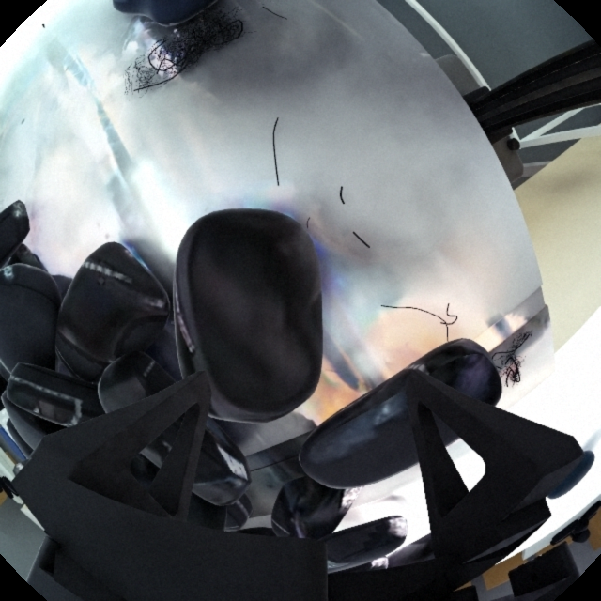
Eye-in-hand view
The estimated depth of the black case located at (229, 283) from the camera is 0.12 metres.
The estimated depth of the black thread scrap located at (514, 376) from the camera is 0.16 metres.
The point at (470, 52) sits 0.60 metres from the camera.
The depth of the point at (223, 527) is 0.14 metres.
